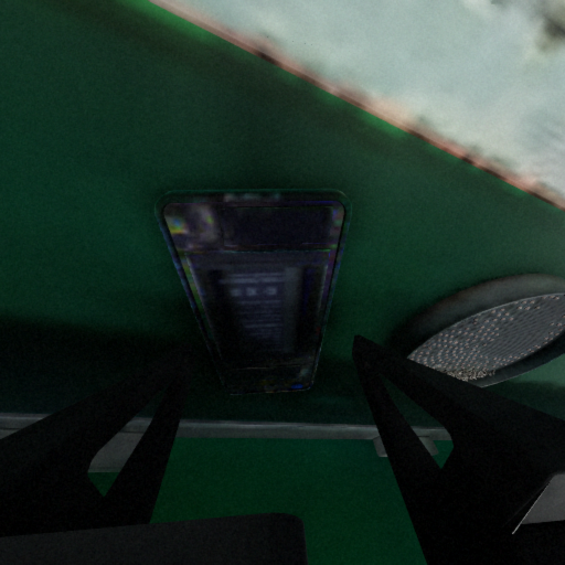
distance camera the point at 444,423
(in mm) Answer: I'd estimate 57 millimetres.
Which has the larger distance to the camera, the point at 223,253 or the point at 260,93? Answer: Probably the point at 223,253.
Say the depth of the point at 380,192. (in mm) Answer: I'd estimate 81 millimetres.
